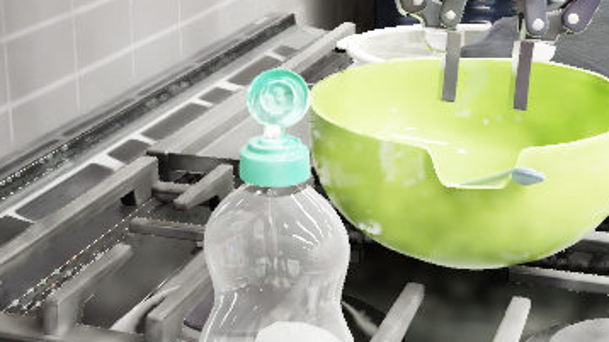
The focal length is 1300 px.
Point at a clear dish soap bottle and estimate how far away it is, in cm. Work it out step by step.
Position in the image: (259, 300)
Endpoints: (205, 227), (344, 227)
Apparent size = 344 - 205 = 139 px
Actual size: about 5.9 cm
Depth = focal length * actual size / apparent size = 1300 * 5.9 / 139 = 55.2 cm
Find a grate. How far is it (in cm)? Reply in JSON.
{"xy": [63, 315], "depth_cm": 67.9}
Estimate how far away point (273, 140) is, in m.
0.541
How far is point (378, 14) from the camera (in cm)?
146.1
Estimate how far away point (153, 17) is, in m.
1.121
